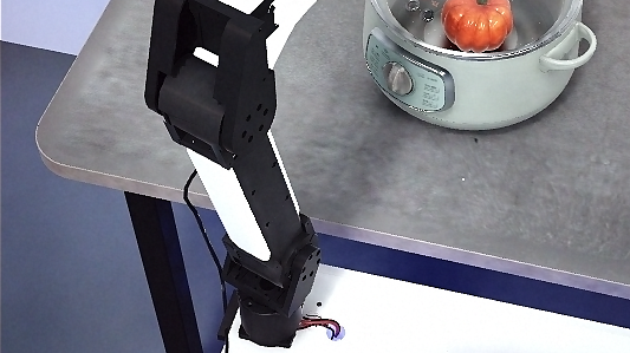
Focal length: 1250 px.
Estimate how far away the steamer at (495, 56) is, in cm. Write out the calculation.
Physical size ≈ 24.8 cm
Edges: (366, 63), (594, 51)
Apparent size = √((594 − 366)² + (63 − 51)²) = 228 px
Distance = focal length × physical size ÷ apparent size = 1250 × 24.8 ÷ 228 = 136.0 cm
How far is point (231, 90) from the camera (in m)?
0.910
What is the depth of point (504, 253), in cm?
131.1
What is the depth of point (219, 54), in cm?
90.4
